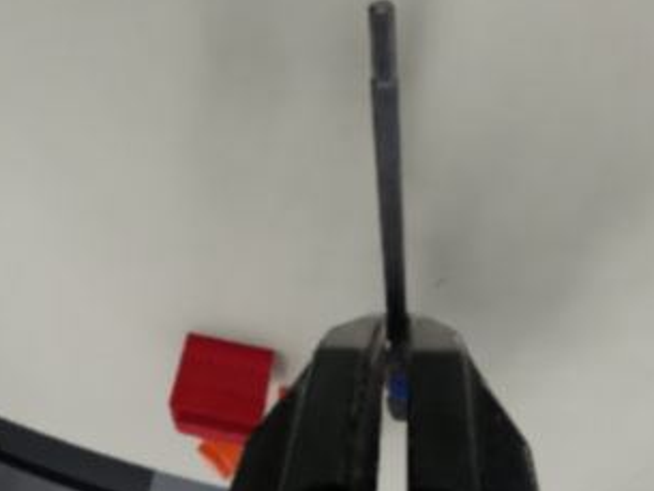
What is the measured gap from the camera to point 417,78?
4.62 inches

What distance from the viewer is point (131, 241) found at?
172 mm

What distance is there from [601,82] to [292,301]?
11.2cm

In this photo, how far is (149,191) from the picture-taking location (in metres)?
0.15

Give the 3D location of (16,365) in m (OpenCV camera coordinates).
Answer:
(-0.154, 0.062, 0.263)

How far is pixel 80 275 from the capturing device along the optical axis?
191 mm

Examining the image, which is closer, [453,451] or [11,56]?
[453,451]

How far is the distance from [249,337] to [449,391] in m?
0.14

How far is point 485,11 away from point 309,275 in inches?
3.69

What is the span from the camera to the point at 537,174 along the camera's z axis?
0.436ft

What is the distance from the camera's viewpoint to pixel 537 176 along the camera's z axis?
13.3 cm

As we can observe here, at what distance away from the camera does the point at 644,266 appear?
0.506 feet

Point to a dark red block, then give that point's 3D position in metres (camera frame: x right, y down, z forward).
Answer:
(230, 374), at (-0.033, 0.044, 0.198)

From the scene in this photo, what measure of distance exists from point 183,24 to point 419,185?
66mm

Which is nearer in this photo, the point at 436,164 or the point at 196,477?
the point at 436,164

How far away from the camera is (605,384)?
8.23 inches

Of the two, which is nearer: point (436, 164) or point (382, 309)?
point (436, 164)

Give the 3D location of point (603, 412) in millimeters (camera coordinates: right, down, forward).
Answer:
(115, 75, 229)
